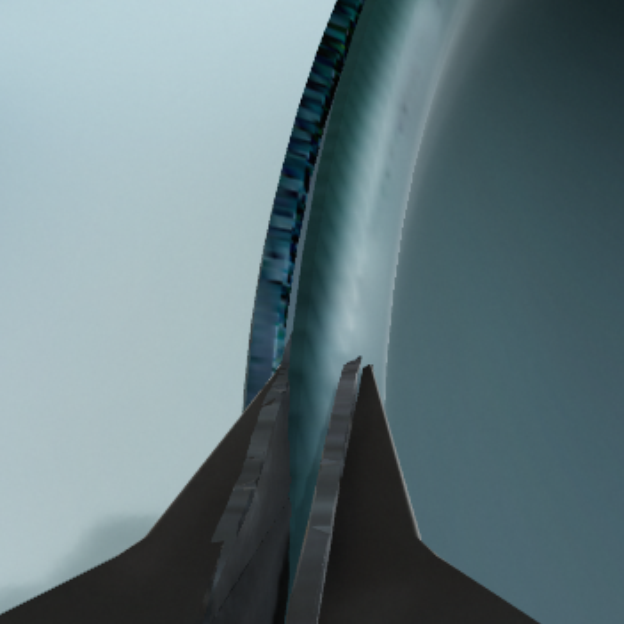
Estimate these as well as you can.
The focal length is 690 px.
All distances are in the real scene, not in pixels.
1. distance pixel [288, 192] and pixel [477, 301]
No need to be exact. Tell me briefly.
Around 8 centimeters, point to point.
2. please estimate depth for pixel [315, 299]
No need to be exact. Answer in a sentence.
I'd say 6 centimeters.
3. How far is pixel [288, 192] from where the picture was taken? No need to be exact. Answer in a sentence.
It's about 8 centimeters away.
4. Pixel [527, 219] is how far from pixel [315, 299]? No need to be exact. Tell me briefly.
Just about 11 centimeters.
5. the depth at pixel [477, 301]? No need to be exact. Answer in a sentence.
Its depth is about 14 centimeters.
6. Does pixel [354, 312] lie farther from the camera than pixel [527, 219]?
no
